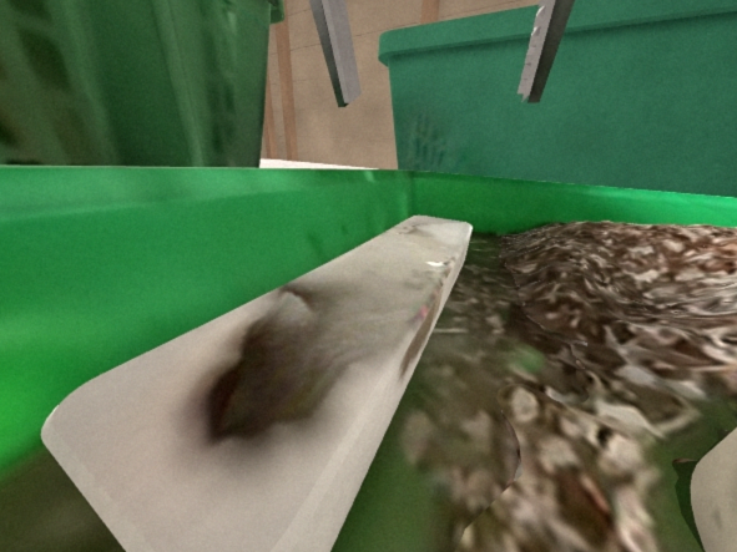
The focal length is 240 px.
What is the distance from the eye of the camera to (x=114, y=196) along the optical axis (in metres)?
0.073

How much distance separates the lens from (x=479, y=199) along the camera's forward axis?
10.45 inches

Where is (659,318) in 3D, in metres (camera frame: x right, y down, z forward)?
(0.128, 0.019, 0.102)

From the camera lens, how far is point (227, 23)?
0.709ft

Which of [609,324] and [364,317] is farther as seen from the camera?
[609,324]

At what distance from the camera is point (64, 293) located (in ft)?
0.210

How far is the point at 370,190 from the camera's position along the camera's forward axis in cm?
20.2

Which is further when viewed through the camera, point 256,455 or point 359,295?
point 359,295

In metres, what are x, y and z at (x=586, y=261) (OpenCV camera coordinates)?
(0.133, -0.009, 0.142)

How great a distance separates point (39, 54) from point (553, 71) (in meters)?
0.417

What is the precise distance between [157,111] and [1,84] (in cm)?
7.8

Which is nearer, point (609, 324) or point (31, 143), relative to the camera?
point (609, 324)

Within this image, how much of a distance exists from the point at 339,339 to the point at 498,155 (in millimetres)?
363

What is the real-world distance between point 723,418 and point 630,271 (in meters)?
0.100

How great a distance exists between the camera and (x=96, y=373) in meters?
0.070

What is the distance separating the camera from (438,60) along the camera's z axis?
30.4 cm

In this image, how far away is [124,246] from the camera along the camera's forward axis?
0.073 metres

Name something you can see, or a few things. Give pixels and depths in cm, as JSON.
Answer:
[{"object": "stained white block", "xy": [185, 449], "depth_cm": 3.8}]
